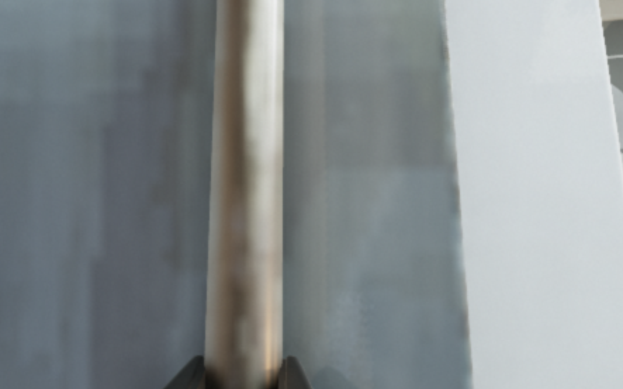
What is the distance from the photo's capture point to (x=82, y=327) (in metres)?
0.147

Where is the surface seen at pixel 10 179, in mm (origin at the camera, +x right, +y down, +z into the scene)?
(-68, -4, 159)

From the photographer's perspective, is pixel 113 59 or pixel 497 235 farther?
pixel 497 235

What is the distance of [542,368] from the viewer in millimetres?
269

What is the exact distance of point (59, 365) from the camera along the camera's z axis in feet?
0.477

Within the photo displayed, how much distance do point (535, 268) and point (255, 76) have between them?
19.3 cm

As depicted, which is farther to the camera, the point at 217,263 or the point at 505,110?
the point at 505,110

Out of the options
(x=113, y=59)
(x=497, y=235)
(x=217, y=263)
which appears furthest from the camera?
(x=497, y=235)

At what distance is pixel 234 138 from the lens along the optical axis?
0.116 metres

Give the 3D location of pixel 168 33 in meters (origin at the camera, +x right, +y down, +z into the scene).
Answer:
(-0.033, -0.038, 0.163)

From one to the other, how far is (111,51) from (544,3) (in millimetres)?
212

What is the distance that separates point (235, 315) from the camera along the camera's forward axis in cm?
10.8

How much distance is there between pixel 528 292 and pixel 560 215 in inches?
1.32

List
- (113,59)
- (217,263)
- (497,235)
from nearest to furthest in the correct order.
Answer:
(217,263) → (113,59) → (497,235)

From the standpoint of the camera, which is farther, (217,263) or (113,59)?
(113,59)

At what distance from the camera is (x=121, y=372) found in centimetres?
14.3

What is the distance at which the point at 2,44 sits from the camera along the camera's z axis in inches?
6.65

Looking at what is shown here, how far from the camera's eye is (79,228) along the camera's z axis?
15.3 cm

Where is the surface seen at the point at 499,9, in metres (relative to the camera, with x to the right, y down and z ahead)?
(0.082, -0.081, 0.310)

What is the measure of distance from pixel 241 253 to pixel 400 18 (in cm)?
7.1

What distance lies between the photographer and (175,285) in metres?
0.146

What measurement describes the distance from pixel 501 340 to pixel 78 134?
0.184 m
